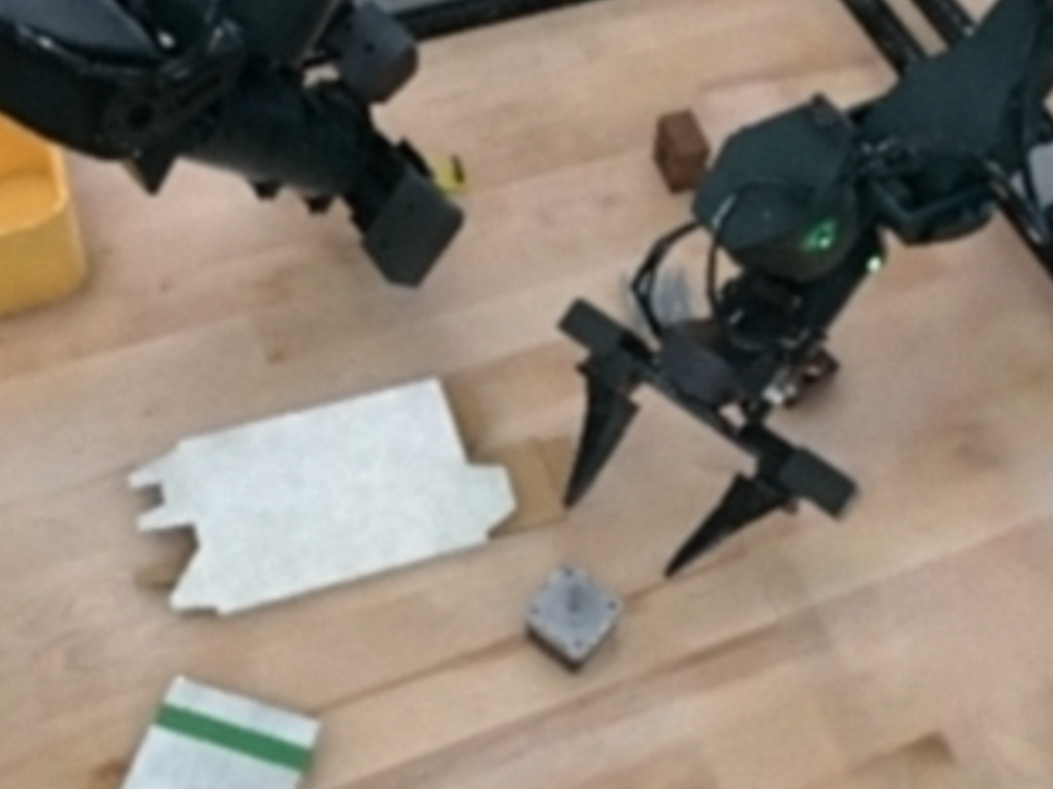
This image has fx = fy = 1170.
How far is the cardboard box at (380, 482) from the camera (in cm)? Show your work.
Real span ≈ 23.1 cm
Edge pixels: (196, 529), (567, 436)
Apparent span = sqrt((567 - 196)^2 + (529 - 436)^2) = 382 px
Depth = focal length * real span / apparent span = 1170 * 23.1 / 382 = 70.8 cm
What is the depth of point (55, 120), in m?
0.492
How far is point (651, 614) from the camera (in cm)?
69.1
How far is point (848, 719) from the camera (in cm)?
66.5
